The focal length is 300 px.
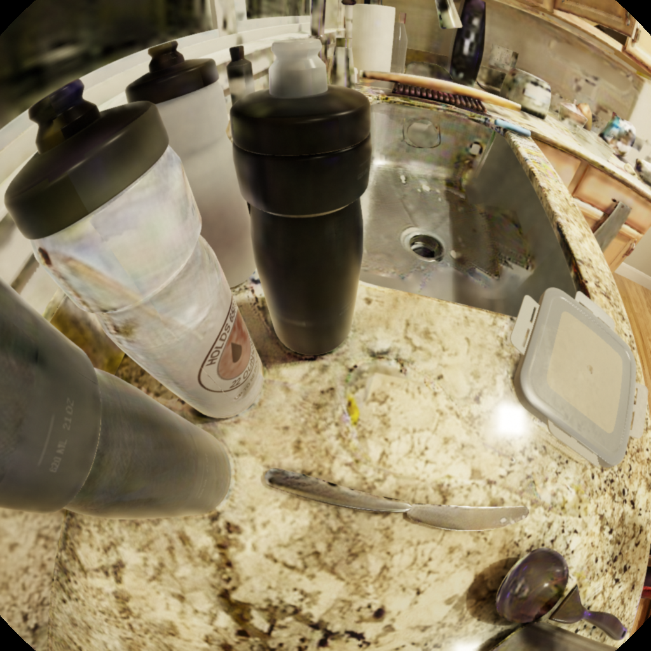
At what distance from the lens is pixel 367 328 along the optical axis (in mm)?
276

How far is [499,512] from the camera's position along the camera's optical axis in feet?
0.60

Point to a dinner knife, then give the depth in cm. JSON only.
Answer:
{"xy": [441, 518], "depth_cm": 18.4}

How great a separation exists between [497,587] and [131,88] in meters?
0.45

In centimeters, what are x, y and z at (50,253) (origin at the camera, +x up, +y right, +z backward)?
(2.3, -8.9, -6.7)

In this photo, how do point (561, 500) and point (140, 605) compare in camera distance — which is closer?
point (140, 605)

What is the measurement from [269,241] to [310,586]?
0.24 meters

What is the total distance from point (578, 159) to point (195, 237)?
1.28m

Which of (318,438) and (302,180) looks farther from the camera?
(318,438)

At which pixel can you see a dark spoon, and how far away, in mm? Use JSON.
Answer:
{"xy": [522, 597], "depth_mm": 135}

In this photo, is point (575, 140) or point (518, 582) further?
point (575, 140)

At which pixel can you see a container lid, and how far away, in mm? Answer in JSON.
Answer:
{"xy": [606, 404], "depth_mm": 214}

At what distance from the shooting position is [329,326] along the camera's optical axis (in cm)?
22.0

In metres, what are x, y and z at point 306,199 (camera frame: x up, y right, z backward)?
(0.055, -0.009, -0.125)

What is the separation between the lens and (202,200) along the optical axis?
0.664 ft

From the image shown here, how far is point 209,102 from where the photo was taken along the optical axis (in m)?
0.15

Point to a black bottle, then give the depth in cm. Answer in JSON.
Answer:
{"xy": [310, 208], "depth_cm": 12.9}

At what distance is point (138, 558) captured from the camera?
16.1cm

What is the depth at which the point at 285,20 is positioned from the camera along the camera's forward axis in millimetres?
516

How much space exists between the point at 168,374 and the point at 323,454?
132mm

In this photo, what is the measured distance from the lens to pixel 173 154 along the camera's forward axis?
0.09 metres
